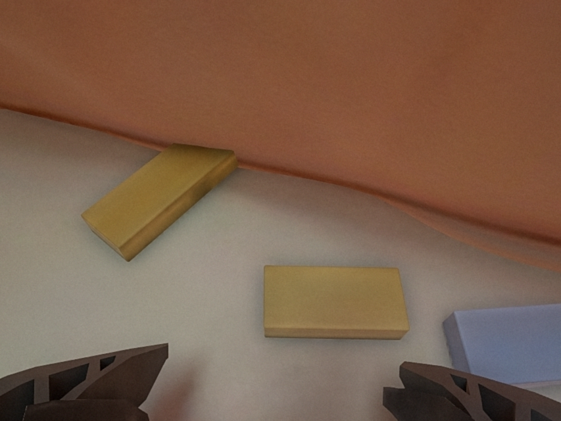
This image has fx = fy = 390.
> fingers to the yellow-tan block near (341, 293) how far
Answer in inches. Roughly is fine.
2in.
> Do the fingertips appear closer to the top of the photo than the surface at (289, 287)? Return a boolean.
False.
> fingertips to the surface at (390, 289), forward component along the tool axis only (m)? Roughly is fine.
0.05m.
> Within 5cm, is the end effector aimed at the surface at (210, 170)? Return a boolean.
False
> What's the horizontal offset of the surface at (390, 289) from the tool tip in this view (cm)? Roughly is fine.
4cm right.
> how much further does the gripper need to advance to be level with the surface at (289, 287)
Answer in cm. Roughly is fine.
5cm.
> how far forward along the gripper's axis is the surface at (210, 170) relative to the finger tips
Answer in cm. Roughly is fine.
8cm.
